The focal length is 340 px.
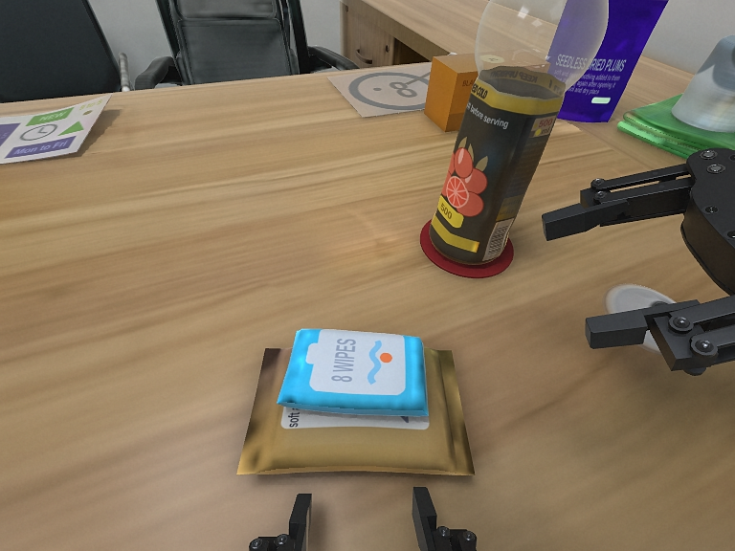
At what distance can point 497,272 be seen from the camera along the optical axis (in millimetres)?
312

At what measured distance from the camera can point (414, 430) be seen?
0.189 meters

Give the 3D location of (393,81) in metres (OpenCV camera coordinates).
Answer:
(0.048, -0.351, 0.614)

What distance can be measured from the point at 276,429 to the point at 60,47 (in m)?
1.545

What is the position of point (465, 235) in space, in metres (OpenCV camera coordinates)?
(0.084, -0.034, 0.291)

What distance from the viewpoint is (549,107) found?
0.215 metres

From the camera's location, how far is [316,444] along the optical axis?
18.2 cm

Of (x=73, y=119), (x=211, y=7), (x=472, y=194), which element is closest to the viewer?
(x=472, y=194)

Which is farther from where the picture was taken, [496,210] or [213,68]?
[213,68]

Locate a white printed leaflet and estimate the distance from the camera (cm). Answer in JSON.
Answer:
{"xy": [65, 132], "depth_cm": 43.6}

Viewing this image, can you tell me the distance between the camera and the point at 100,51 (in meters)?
1.129

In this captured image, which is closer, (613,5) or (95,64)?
(613,5)

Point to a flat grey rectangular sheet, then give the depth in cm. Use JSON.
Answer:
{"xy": [405, 90], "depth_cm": 59.0}

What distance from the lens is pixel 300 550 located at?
0.458 feet

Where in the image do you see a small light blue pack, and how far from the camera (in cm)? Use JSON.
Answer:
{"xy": [391, 379], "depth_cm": 18.5}

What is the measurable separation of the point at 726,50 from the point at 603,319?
1.787 feet

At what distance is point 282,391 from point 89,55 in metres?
1.514

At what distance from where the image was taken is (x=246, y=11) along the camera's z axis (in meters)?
0.991

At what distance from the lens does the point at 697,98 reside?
18.17 inches

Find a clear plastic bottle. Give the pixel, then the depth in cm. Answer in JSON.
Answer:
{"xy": [517, 36], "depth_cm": 18.6}

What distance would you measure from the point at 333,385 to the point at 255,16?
1204 millimetres
